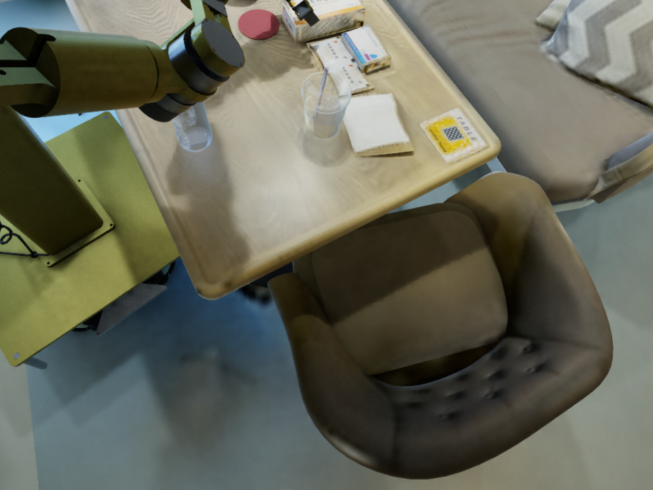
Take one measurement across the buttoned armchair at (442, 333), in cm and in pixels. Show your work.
Real size: about 60.4 cm
Opposite edges: (304, 403), (584, 263)
Apparent size = sqrt((584 - 304)^2 + (403 - 263)^2) = 313 px
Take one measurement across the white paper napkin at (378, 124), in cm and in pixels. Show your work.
Real size: about 11.3 cm
Opposite edges: (348, 134), (400, 117)
Apparent size = sqrt((400 - 348)^2 + (134 - 117)^2) = 55 px
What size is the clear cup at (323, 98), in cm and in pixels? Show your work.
Real size: about 12.9 cm
Opposite edges: (310, 134), (333, 72)
Apparent size = sqrt((333 - 310)^2 + (134 - 72)^2) = 66 px
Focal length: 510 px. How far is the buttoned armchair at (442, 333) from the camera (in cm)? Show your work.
Depth = focal length * real size / apparent size = 510 * 60.4 / 313 = 98.4 cm
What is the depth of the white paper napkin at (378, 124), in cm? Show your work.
Depth = focal length * real size / apparent size = 510 * 11.3 / 55 = 104.8 cm
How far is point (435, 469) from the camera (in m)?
0.770
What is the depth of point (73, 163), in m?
1.362
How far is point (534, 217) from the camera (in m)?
1.110
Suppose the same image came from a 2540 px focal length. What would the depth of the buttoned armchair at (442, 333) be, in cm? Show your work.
Depth = focal length * real size / apparent size = 2540 * 60.4 / 313 = 490.1 cm
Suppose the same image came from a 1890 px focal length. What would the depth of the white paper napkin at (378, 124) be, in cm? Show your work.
Depth = focal length * real size / apparent size = 1890 * 11.3 / 55 = 388.3 cm
